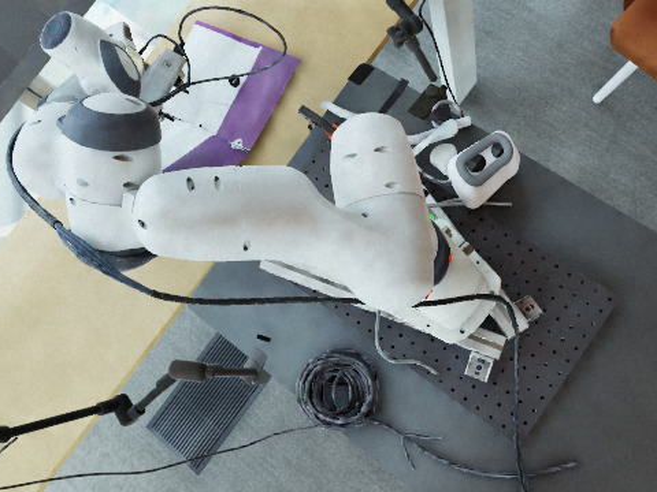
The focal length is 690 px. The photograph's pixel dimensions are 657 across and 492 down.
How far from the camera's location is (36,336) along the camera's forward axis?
5.018 feet

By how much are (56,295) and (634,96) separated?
5.605 ft

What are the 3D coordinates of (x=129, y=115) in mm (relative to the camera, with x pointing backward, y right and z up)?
(-757, -218, 143)

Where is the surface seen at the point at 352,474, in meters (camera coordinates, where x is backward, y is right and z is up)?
(-2.018, 0.070, -0.669)

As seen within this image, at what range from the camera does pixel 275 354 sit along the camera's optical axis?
50.74 inches

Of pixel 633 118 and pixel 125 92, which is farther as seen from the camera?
pixel 633 118

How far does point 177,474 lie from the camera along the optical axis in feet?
7.03

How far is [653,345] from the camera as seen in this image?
1.15 m

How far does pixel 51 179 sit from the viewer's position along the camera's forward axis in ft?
2.73

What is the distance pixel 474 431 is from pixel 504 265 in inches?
11.44

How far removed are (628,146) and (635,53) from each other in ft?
1.47

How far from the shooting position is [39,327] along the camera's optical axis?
1533 millimetres

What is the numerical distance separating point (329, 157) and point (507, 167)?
1.112 feet

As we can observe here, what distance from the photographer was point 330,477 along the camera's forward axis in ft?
6.66

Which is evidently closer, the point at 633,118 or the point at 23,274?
the point at 23,274

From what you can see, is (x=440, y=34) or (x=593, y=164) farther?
(x=593, y=164)

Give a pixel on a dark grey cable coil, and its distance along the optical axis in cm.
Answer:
(367,398), 120.4 cm

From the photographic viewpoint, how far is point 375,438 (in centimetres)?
121.5

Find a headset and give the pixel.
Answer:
[485,164]
